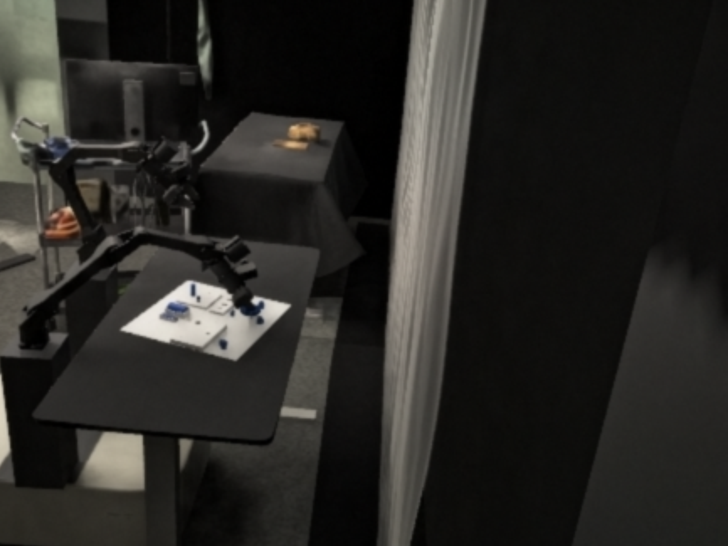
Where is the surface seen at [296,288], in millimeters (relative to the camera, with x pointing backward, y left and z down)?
(-2632, 233, 52)

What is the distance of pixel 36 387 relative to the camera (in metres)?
2.15

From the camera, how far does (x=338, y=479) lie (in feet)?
9.41

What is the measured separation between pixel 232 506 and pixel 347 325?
140.6 cm

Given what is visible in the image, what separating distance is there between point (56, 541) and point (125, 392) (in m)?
0.76

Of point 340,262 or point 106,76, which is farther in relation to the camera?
point 340,262

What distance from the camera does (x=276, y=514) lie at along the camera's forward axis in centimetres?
269.3

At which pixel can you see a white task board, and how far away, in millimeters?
(204, 328), 2291 millimeters

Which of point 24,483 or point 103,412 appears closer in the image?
point 103,412

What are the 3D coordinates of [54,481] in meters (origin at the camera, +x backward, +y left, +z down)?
(-2.293, 0.921, 0.620)

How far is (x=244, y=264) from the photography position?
2.34 meters

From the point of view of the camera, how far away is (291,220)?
3.69m

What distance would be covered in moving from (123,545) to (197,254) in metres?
0.97

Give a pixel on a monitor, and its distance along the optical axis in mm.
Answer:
(138, 106), 3363 mm

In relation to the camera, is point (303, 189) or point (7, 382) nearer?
point (7, 382)

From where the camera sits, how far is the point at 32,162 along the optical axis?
326.1 centimetres

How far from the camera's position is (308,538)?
8.546 feet

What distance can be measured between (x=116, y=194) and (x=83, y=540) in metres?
1.79

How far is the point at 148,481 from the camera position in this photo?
2017 millimetres
